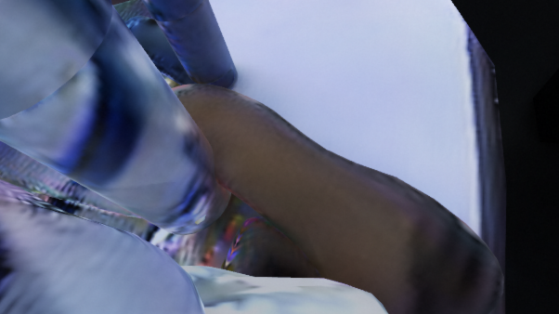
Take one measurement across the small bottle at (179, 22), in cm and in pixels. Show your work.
Physical span ≈ 3.8 cm
Endpoints: (161, 30), (212, 9)
Apparent span = √((212 − 161)² + (30 − 9)²) = 55 px
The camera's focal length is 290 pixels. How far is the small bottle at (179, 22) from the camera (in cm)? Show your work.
Distance from the camera = focal length × physical span ÷ apparent span = 290 × 3.8 ÷ 55 = 20.0 cm
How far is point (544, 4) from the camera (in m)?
0.51
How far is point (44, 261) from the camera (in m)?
0.08
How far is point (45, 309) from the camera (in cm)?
6.8
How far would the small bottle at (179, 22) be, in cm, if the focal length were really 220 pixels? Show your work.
Distance from the camera = focal length × physical span ÷ apparent span = 220 × 3.8 ÷ 55 = 15.2 cm
